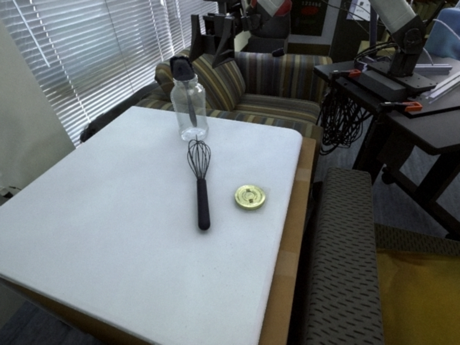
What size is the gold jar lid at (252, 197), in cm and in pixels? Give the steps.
Real size ~ 6.5 cm
Endpoints: (234, 197), (265, 197)
Size in pixels = 265 - 234 = 31 px
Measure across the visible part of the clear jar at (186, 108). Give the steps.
Real size ~ 8.2 cm
Endpoints: (174, 111), (205, 105)
Size in pixels = sqrt((205 - 174)**2 + (111 - 105)**2) = 32 px
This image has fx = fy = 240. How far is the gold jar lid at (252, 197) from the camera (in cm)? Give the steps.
Depth = focal length * real size / size in pixels = 240 * 6.5 / 31 = 50.3 cm
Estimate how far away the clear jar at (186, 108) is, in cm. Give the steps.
Depth = focal length * real size / size in pixels = 240 * 8.2 / 32 = 61.5 cm
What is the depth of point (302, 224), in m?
0.521
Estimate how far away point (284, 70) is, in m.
1.343
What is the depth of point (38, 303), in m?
0.672
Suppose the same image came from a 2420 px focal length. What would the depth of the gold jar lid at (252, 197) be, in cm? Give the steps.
Depth = focal length * real size / size in pixels = 2420 * 6.5 / 31 = 507.4 cm
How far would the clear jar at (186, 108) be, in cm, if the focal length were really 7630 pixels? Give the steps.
Depth = focal length * real size / size in pixels = 7630 * 8.2 / 32 = 1955.2 cm
